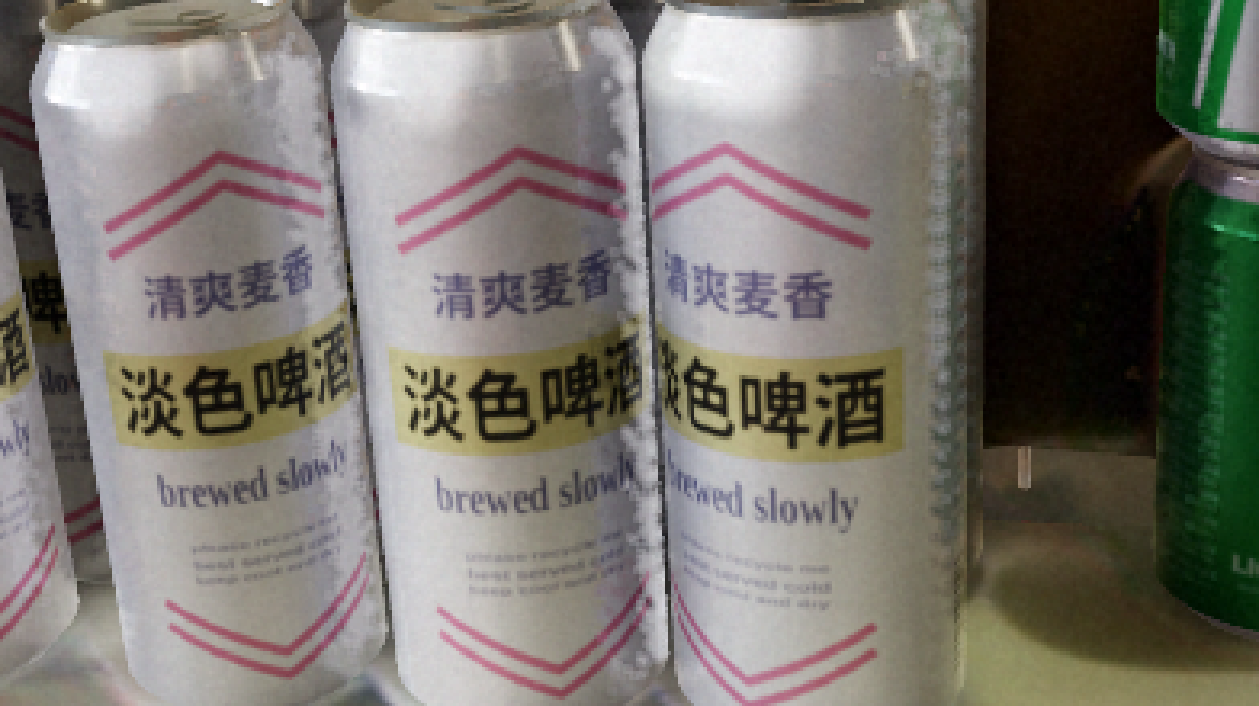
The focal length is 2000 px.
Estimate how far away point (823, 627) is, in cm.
40.7
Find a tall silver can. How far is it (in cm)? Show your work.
Location: (197, 499)
Edges: (77, 373), (352, 327)
Span in the image = sqrt((352 - 77)**2 + (373 - 327)**2) = 279 px
Physical span ~ 6.1 cm
Depth = focal length * physical span / span in the image = 2000 * 6.1 / 279 = 43.7 cm
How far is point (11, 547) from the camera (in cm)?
47.7
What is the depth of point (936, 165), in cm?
37.9
